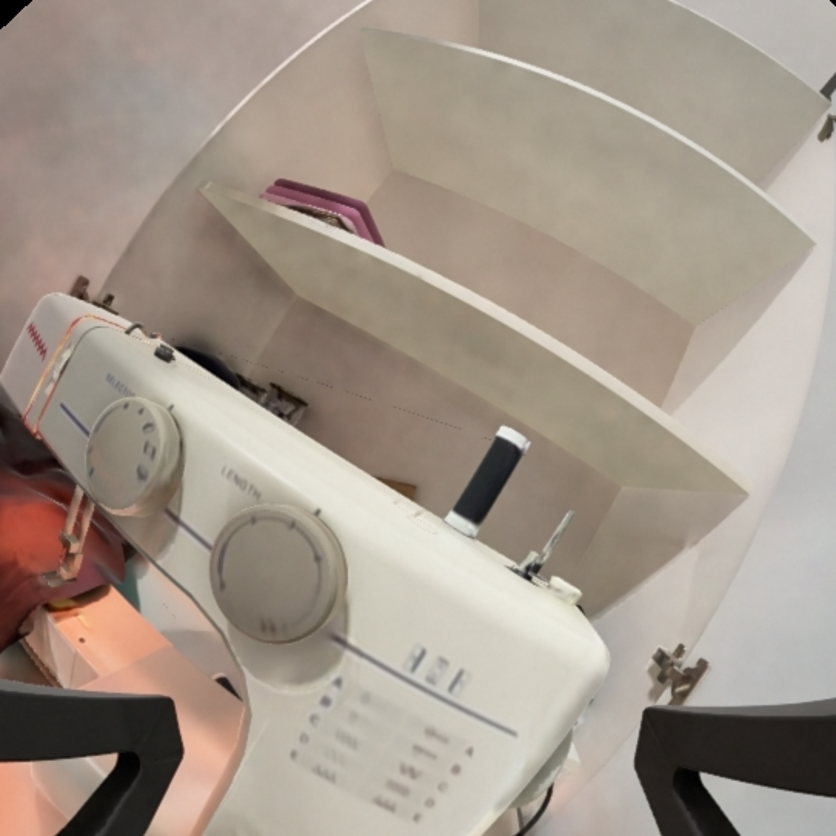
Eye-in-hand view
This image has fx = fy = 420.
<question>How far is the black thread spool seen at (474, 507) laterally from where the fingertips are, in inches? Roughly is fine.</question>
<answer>1in right</answer>
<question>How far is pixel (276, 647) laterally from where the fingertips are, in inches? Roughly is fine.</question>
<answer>2in left</answer>
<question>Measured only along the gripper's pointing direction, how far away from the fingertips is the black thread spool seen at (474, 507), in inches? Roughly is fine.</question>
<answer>6in</answer>
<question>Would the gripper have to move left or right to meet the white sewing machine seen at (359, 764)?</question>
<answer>left</answer>
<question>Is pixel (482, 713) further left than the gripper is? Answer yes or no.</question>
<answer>no</answer>
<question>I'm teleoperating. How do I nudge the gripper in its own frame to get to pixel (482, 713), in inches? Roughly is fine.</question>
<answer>1in right, 1in down, 2in forward</answer>
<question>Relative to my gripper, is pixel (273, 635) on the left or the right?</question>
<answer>left</answer>
